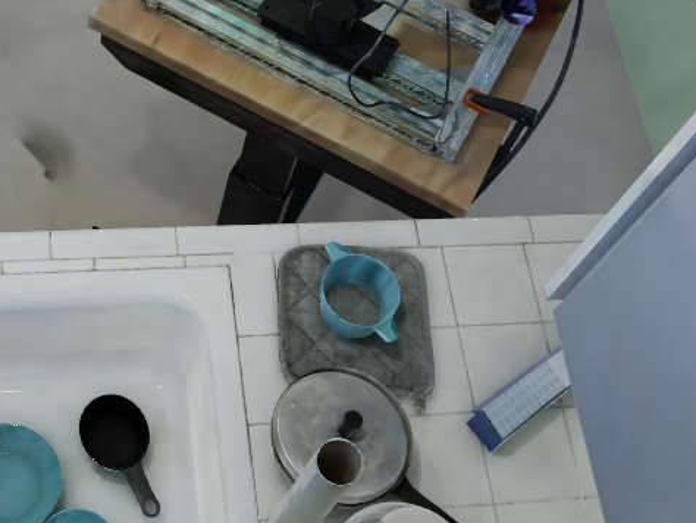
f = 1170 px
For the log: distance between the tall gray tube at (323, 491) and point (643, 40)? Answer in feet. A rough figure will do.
approximately 7 feet
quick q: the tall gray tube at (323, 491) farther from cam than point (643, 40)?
no
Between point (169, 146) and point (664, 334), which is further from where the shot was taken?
point (169, 146)
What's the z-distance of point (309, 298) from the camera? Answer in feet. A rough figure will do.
approximately 5 feet
